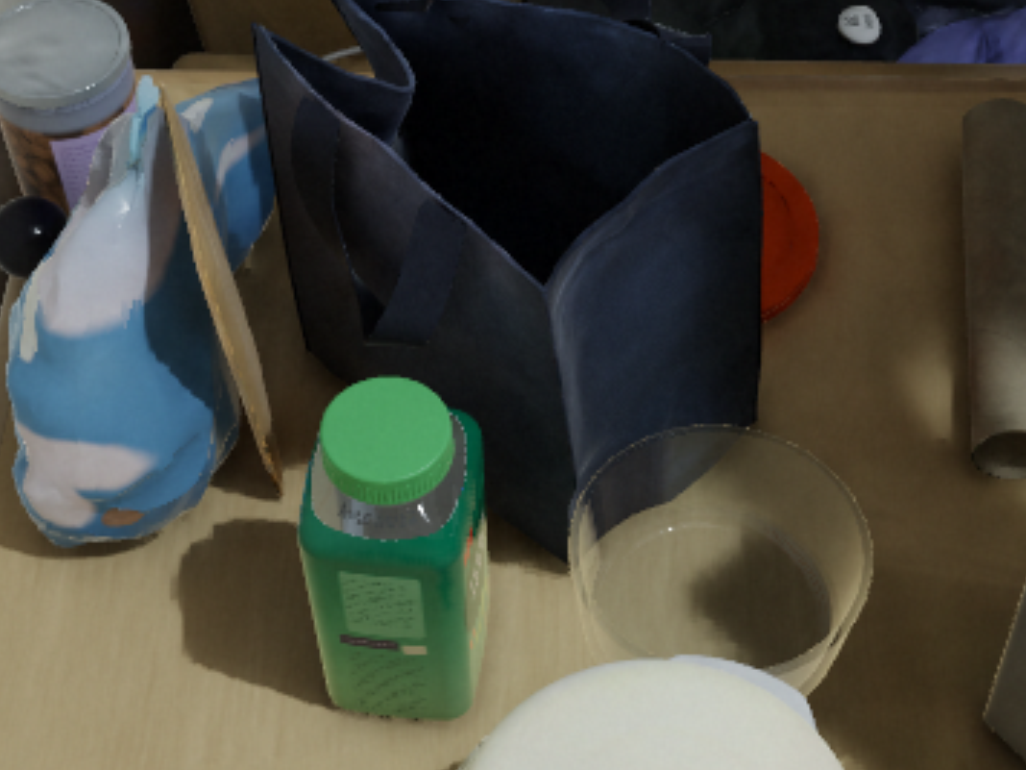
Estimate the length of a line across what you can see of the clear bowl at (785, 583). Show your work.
Actual size ≈ 14.9 cm
Edges: (570, 530), (870, 576)
Apparent size = sqrt((870 - 570)^2 + (576 - 530)^2) = 304 px
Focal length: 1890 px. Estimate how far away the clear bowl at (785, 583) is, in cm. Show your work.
Depth = focal length * actual size / apparent size = 1890 * 14.9 / 304 = 92.6 cm
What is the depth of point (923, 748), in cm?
94.9
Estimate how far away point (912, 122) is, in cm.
120.2
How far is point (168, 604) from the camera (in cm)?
100.3
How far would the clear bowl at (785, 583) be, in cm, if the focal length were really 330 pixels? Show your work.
Depth = focal length * actual size / apparent size = 330 * 14.9 / 304 = 16.2 cm
